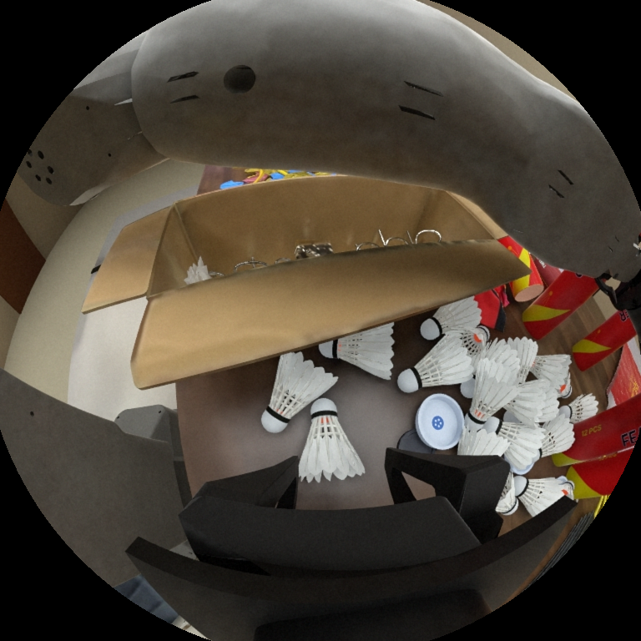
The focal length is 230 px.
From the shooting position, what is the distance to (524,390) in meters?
0.17

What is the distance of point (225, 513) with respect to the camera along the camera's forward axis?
0.132 feet

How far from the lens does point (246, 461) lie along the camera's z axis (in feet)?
0.60

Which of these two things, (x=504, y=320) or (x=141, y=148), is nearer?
(x=141, y=148)

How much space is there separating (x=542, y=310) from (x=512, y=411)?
18.2 centimetres

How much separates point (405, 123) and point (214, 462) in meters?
0.27

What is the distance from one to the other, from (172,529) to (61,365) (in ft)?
5.71

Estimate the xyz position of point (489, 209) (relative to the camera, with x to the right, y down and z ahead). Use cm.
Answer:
(8.1, -5.3, 8.3)

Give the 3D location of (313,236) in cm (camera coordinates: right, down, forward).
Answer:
(-0.9, -10.9, 29.0)

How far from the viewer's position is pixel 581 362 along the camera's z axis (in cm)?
23.0

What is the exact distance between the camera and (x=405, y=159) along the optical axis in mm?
67

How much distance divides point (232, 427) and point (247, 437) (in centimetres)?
1.8

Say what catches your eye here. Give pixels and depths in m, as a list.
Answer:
- white tube cap (438, 411): 0.211 m
- shuttlecock (497, 378): 0.194 m

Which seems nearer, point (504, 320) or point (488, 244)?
point (488, 244)

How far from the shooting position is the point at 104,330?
1.04m

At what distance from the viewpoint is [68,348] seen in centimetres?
93.8

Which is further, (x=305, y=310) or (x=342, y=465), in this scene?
(x=342, y=465)

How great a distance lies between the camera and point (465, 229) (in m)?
0.24
